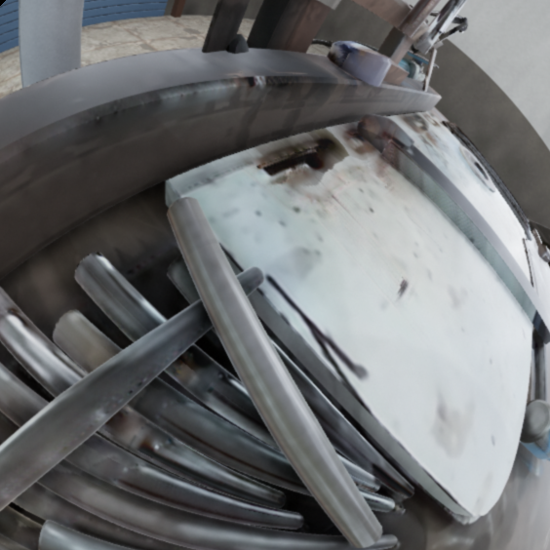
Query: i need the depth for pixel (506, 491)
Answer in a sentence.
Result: It's roughly 12.8 centimetres from the lens.
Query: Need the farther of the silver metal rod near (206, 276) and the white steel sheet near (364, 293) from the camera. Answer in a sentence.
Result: It would be the white steel sheet.
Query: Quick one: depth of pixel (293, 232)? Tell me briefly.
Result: Estimated at 12.3 centimetres.
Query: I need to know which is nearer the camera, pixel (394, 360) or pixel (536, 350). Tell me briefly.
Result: Should be pixel (394, 360).
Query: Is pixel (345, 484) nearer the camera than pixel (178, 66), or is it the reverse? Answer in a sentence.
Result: I'd say pixel (345, 484).
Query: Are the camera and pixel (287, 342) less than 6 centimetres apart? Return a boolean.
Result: false
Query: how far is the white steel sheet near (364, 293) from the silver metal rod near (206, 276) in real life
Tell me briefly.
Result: Straight line: 8.0 centimetres.
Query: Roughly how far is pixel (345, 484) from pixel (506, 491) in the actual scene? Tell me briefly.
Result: About 23.6 centimetres, straight-line.
